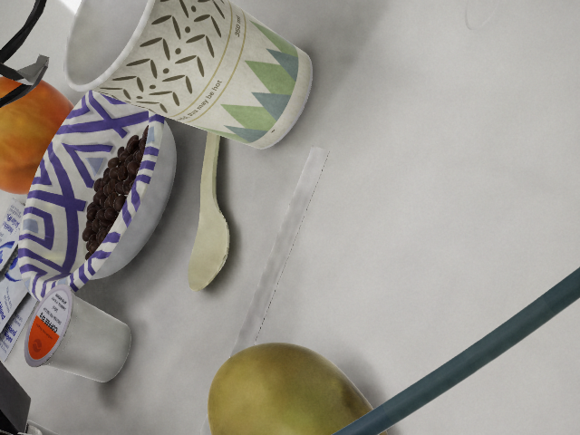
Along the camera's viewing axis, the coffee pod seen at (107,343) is 1.117 metres out.
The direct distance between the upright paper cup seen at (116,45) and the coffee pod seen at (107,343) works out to 0.168 metres.
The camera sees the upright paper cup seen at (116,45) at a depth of 1.088 metres.
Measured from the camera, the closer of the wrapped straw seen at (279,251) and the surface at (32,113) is the wrapped straw seen at (279,251).
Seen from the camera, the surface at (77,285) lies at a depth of 1.135 metres.
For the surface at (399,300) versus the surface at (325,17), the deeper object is the surface at (325,17).
